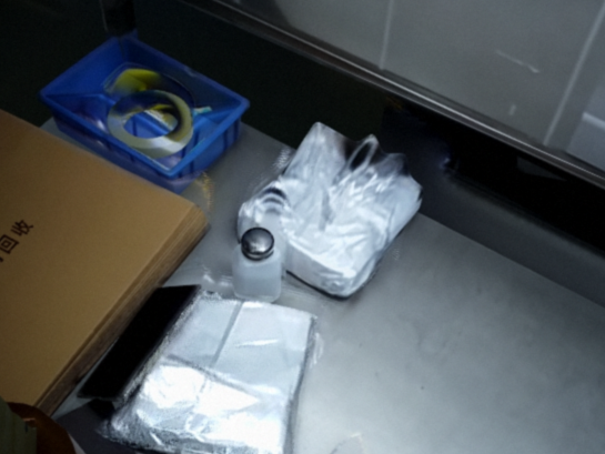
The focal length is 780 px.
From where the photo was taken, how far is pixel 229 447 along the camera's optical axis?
0.86 m

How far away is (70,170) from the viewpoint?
3.434 feet

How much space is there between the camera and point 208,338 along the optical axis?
3.040ft

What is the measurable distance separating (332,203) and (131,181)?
268 mm

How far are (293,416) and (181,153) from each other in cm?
43.9

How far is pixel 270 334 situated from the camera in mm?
937

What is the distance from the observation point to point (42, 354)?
2.909 feet

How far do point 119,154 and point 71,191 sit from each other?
9.7cm

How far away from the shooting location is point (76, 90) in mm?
1156

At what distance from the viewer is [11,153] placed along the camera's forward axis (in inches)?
41.72

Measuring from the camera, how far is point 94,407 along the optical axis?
90.4 cm

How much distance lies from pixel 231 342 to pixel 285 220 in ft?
0.60

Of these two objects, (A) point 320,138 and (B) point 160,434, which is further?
(A) point 320,138

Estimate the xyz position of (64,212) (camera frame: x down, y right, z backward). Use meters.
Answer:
(-0.018, -0.304, -1.006)

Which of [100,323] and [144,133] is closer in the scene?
[100,323]

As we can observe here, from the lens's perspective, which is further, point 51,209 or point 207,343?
point 51,209

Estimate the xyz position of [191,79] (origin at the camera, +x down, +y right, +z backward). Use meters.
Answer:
(-0.217, -0.163, -1.151)
